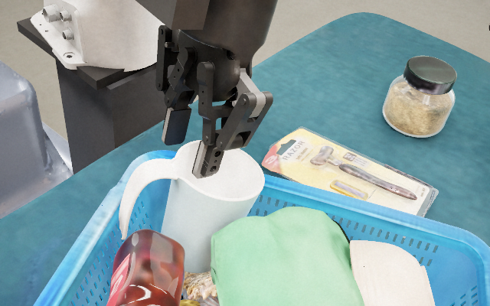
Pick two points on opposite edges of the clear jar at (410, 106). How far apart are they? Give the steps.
Actual size ≈ 8.6 cm
Edge pixels: (385, 99), (447, 117)
Apparent size = √((447 - 385)² + (117 - 99)²) = 65 px
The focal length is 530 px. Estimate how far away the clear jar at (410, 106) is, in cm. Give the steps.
Distance from the camera = focal length · actual size / apparent size = 530 · 8.6 / 65 = 70.1 cm
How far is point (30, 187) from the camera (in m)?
0.78
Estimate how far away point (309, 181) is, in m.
0.65
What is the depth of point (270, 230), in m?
0.41
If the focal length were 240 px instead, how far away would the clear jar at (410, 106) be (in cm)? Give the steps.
Distance from the camera = focal length · actual size / apparent size = 240 · 8.6 / 65 = 31.8 cm
